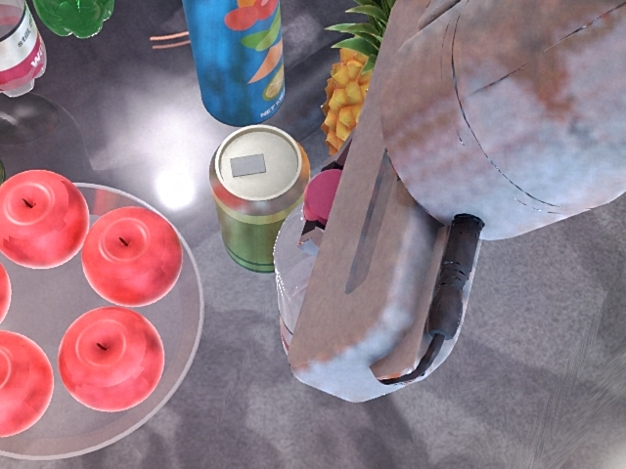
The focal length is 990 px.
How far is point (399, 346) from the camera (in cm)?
35.3
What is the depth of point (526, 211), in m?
0.34
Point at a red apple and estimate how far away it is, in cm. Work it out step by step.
Pixel: (92, 348)
Opposite edges: (57, 359), (164, 359)
Size in pixels = 164 - 57 = 107 px
True size ~ 6.8 cm
Distance from the camera = focal length * true size / size in pixels = 990 * 6.8 / 107 = 62.9 cm
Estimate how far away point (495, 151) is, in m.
0.32
